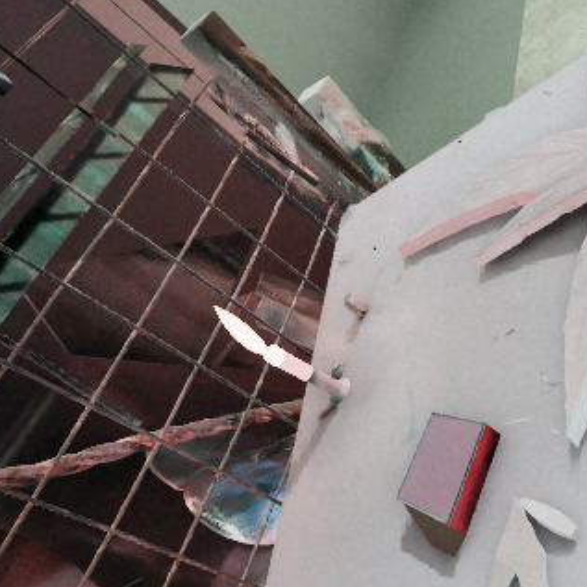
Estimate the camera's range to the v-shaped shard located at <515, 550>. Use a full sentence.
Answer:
Measured from the camera, the v-shaped shard located at <515, 550> is 26.2 centimeters away.
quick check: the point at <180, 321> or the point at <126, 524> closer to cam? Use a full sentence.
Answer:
Between the point at <180, 321> and the point at <126, 524>, the lens is nearest to the point at <180, 321>.
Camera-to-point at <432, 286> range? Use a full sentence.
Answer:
Looking through the camera, the point at <432, 286> is about 42.1 centimeters away.
